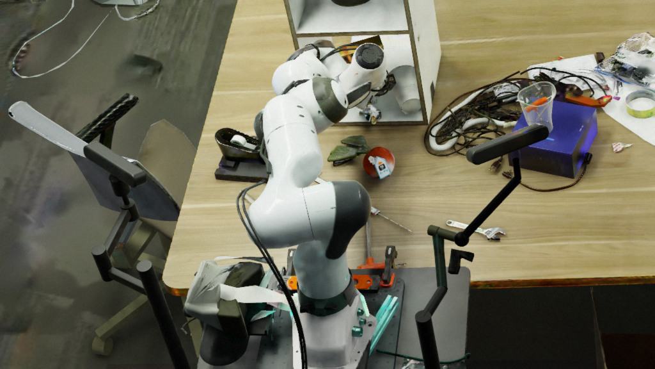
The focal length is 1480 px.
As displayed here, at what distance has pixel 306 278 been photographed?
304.3cm

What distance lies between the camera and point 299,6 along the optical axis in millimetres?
3734

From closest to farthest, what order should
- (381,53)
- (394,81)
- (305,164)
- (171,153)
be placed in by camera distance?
(305,164), (381,53), (394,81), (171,153)

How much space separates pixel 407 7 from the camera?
3588 millimetres

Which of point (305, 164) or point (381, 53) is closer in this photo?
point (305, 164)

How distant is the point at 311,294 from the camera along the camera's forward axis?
3.073 metres

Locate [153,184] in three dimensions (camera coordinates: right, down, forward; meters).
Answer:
(-0.438, -0.001, 3.726)

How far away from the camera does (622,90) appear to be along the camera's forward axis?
3.815m

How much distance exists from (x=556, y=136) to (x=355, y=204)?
0.857 m

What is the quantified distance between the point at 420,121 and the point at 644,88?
582 mm

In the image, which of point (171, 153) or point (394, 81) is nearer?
point (394, 81)

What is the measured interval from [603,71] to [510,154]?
0.419 metres

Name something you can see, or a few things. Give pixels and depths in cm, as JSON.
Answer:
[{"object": "clear plastic bag", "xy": [632, 55], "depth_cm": 386.3}, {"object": "adjustable wrench", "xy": [494, 232], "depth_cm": 351.5}, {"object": "cable hank", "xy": [457, 118], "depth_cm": 377.3}]

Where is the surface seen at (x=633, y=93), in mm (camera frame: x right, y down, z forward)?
(781, -233, 3767)

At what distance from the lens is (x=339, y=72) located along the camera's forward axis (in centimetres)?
356.5

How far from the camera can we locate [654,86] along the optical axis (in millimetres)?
3769

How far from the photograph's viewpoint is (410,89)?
151.08 inches

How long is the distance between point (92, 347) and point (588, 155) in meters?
1.643
